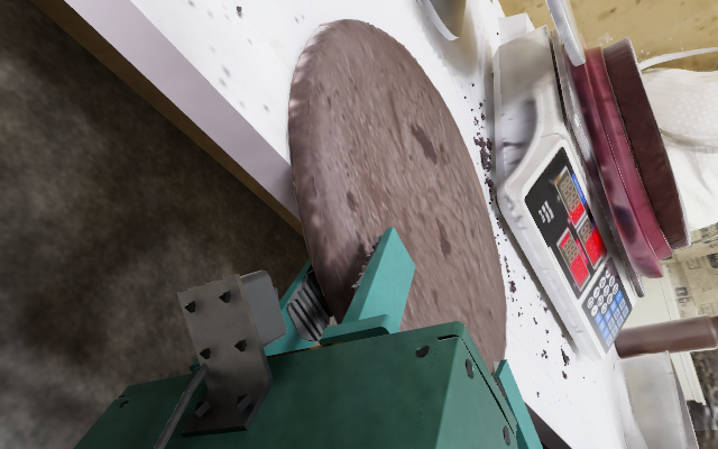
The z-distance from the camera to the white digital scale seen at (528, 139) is 55.9 cm.
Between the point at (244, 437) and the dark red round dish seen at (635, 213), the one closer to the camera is the point at (244, 437).
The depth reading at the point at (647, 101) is 56.0 cm.
